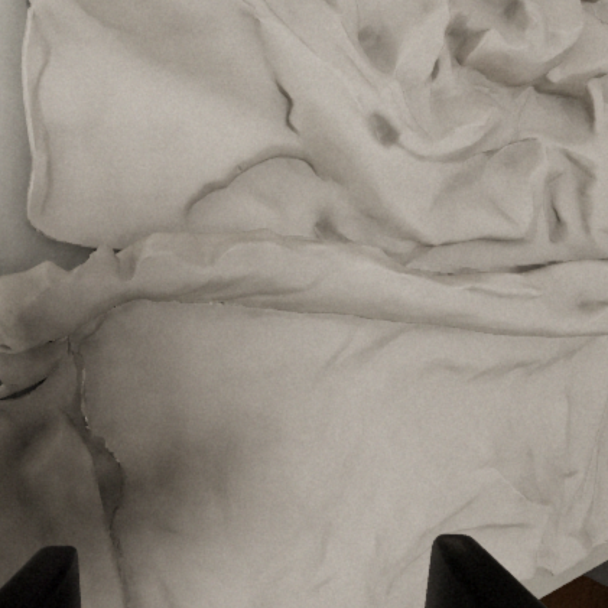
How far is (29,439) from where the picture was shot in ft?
0.80

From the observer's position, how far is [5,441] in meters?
0.24

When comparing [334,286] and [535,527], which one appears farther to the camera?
[535,527]

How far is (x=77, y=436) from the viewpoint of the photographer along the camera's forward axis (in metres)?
0.24

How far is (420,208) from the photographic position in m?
0.30

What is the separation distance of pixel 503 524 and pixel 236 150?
0.841 ft

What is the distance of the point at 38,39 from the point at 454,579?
19.2 cm

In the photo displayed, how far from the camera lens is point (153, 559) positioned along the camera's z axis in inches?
11.11

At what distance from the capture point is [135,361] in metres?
0.26

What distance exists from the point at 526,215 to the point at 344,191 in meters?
0.12

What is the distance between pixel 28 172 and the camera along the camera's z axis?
0.24m

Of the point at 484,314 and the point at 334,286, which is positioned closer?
the point at 334,286

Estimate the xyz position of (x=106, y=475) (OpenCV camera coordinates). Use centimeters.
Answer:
(-6.6, 5.8, 25.9)

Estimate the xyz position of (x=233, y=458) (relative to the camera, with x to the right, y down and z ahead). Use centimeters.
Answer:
(-2.7, 6.0, 30.2)

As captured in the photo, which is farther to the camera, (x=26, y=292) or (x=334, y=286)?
(x=334, y=286)

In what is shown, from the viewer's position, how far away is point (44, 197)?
9.13 inches

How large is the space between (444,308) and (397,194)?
4.8 cm
